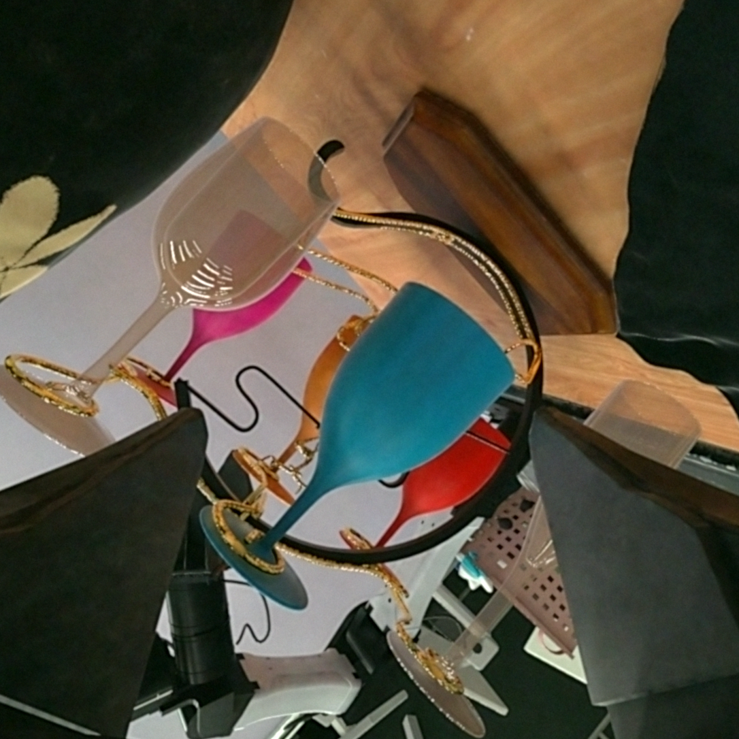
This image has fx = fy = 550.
Out of the spot at column 605, row 247 and the blue wine glass at column 418, row 341, closest to the camera is the blue wine glass at column 418, row 341.
The camera is separated from the clear wine glass at column 261, row 226 by 26 cm.
The distance between the lens and the wine glass rack at column 431, row 137 is 36 cm.
Comparing how far the spot at column 576, row 298 and the spot at column 322, row 71 are from the camera, the nearer is the spot at column 576, row 298.
The picture puts the spot at column 475, row 215 at a depth of 39 cm.
